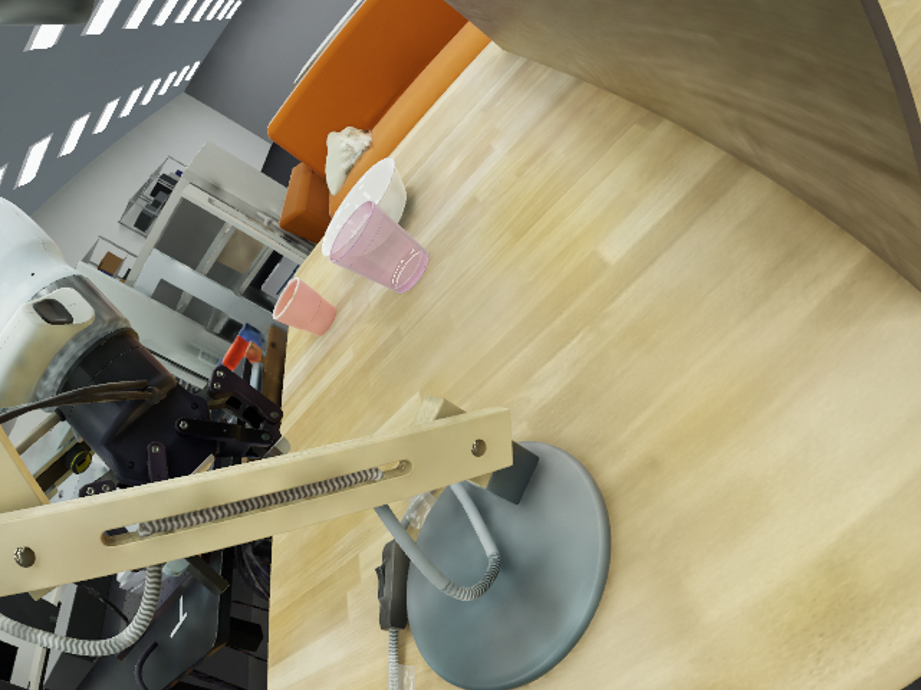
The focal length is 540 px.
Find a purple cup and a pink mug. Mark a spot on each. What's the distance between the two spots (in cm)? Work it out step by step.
Purple cup: pixel (401, 255), depth ≈ 52.5 cm
Pink mug: pixel (302, 302), depth ≈ 66.6 cm
Offset across the image ≈ 12.2 cm
Depth offset = 66.6 - 52.5 = 14.1 cm
Straight-line distance = sqrt(offset across the image^2 + depth offset^2) = sqrt(12.2^2 + 14.1^2) = 18.6 cm
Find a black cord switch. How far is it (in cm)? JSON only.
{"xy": [400, 567], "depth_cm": 35.0}
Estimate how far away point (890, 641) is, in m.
0.117
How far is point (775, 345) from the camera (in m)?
0.209
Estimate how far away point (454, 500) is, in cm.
34.1
